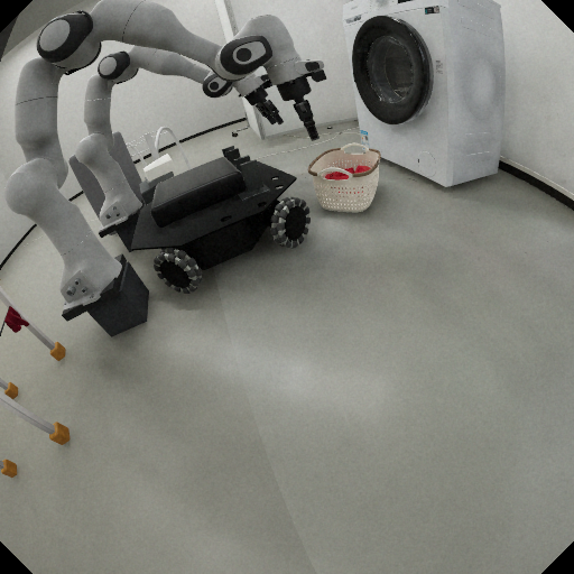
the washing machine drawer at (360,8) depth value = 636 mm
the washing machine door at (389,49) depth = 677 mm
the laundry basket at (363,178) camera depth = 753 mm
point (309,524) distance from viewpoint = 291 mm
distance from the laundry basket at (363,178) to the washing machine drawer at (360,8) = 857 mm
further back: point (127,442) or point (406,260) = Point (406,260)
point (248,187) depth (from camera) = 734 mm
